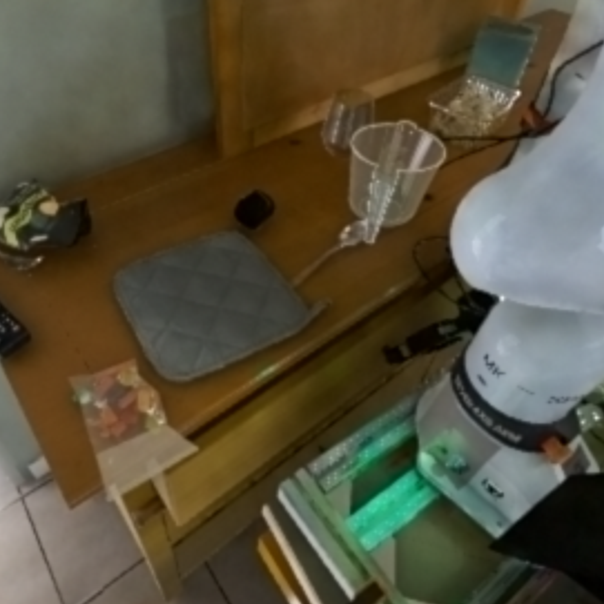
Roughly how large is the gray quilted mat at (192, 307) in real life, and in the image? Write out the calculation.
True span: about 21.2 cm
Edge pixels: (136, 334), (275, 269)
Apparent span = sqrt((275 - 136)^2 + (334 - 269)^2) = 153 px
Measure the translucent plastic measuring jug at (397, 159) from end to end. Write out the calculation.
True span: about 16.1 cm
Edge pixels: (397, 123), (397, 225)
Apparent span = 225 - 123 = 102 px
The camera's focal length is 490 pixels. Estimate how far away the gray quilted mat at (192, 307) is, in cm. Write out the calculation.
Depth = focal length * true span / apparent span = 490 * 21.2 / 153 = 67.9 cm
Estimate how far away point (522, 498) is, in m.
0.52
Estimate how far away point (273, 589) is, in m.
1.18
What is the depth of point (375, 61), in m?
1.00
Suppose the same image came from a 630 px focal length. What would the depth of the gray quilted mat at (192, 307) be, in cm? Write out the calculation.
Depth = focal length * true span / apparent span = 630 * 21.2 / 153 = 87.3 cm
